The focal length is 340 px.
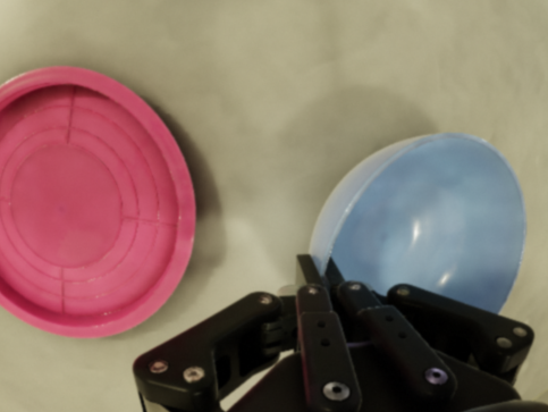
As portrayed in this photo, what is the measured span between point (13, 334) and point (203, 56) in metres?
0.25

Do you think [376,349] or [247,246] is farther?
[247,246]

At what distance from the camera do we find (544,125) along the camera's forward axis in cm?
25.0

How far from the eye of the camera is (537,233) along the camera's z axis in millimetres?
278

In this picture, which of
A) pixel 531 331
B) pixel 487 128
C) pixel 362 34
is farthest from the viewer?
pixel 487 128

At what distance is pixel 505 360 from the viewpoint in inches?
3.01

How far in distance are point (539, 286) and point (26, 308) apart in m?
0.50

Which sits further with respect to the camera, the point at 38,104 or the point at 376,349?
the point at 38,104

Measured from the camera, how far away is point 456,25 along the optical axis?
0.21 meters

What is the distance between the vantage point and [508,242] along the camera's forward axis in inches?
7.33

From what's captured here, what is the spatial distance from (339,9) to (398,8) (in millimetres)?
47

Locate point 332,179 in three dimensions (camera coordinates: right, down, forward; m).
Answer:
(0.039, -0.017, 0.216)

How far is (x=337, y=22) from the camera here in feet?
0.63

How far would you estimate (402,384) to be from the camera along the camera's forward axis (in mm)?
71

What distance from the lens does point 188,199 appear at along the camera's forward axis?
0.18 meters

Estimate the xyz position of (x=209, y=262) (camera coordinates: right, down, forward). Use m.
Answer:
(-0.042, 0.037, 0.212)

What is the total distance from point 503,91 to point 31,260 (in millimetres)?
391

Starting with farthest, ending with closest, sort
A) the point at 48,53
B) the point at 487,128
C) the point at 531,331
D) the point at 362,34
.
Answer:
the point at 487,128
the point at 362,34
the point at 48,53
the point at 531,331

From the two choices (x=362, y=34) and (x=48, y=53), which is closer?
(x=48, y=53)

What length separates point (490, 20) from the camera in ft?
0.70

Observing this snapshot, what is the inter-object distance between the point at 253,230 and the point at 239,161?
0.148 ft

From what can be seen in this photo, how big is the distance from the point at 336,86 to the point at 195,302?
17.0 cm

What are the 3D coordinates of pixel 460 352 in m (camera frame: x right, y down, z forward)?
(0.072, 0.055, 0.107)
